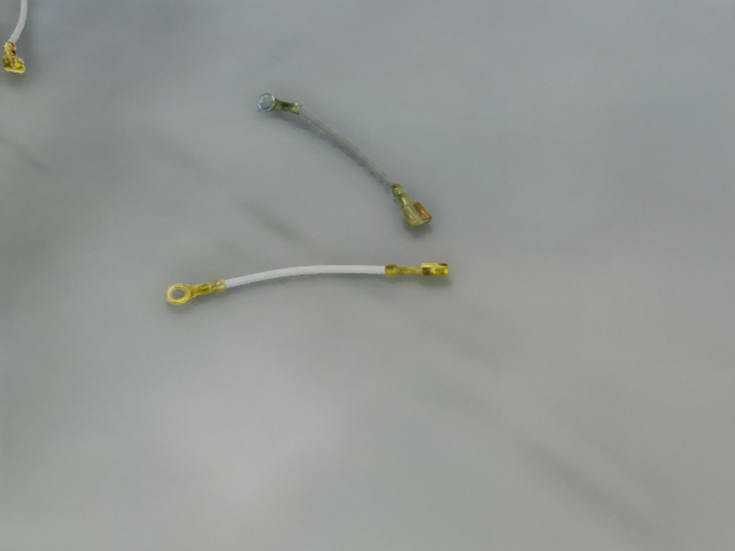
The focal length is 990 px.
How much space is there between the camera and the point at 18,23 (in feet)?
1.176

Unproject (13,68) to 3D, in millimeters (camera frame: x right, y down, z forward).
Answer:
(-121, -71, 339)

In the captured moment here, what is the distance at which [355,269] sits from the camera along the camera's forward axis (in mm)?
284

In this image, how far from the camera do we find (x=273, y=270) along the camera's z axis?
0.284 metres

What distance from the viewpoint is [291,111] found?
1.061ft

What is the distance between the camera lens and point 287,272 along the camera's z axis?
28.4cm

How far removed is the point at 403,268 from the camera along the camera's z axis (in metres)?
0.283

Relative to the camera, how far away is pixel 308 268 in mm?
284

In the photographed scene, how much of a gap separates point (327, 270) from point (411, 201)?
0.116 feet

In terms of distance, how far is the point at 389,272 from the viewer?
282 mm

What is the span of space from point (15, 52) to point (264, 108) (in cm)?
9.2

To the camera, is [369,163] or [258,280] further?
[369,163]

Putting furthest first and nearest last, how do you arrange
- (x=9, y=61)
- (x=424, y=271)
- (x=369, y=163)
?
(x=9, y=61)
(x=369, y=163)
(x=424, y=271)

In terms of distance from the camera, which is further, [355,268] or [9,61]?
[9,61]

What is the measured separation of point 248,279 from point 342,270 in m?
0.027

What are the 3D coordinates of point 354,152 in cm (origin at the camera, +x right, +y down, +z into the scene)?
(-0.4, -3.9, 31.3)

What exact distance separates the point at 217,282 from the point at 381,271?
0.154 ft
